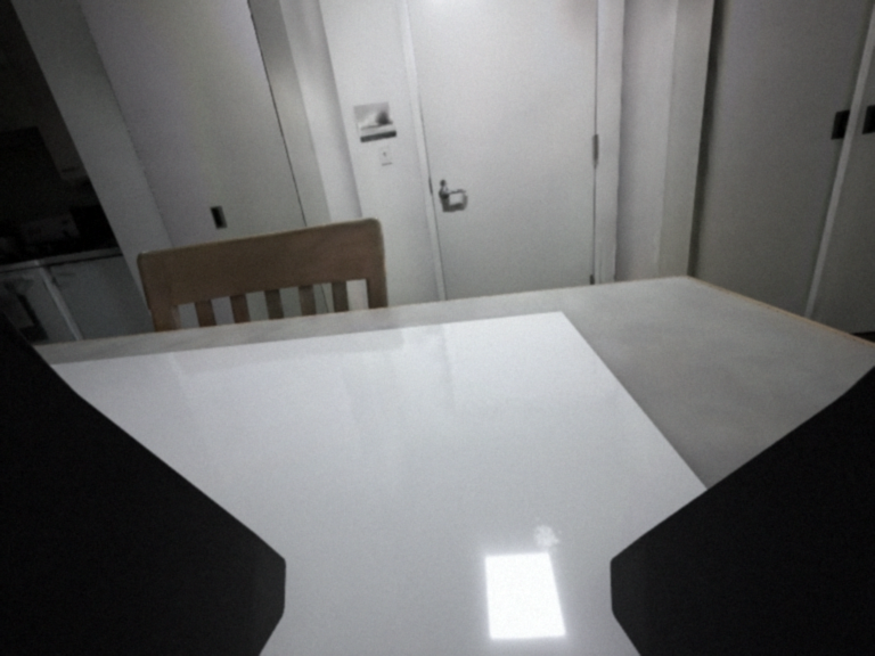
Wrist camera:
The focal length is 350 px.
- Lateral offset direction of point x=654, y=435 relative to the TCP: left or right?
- Right, no doubt.
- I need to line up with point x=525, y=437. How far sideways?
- 4.7 centimetres right or so.
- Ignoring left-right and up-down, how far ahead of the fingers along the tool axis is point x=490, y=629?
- Around 3.5 centimetres forward.
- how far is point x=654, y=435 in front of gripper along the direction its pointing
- Looks like 10.2 centimetres.
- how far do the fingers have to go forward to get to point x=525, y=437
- 11.4 centimetres forward.
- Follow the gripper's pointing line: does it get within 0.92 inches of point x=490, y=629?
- no
